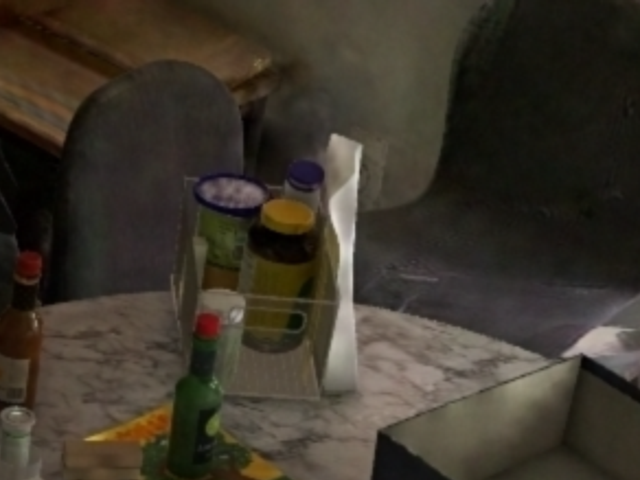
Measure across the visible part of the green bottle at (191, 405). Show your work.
Physical size ~ 4.7 cm
Opposite edges: (173, 403), (220, 409)
Size in pixels = sqrt((220 - 173)**2 + (409 - 403)**2) = 47 px
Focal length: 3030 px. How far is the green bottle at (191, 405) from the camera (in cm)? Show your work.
Distance from the camera = focal length * physical size / size in pixels = 3030 * 4.7 / 47 = 303.0 cm
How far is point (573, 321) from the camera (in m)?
4.056
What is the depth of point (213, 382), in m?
2.990
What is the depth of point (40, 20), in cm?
461.2
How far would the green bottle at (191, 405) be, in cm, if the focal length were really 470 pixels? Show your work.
Distance from the camera = focal length * physical size / size in pixels = 470 * 4.7 / 47 = 47.0 cm
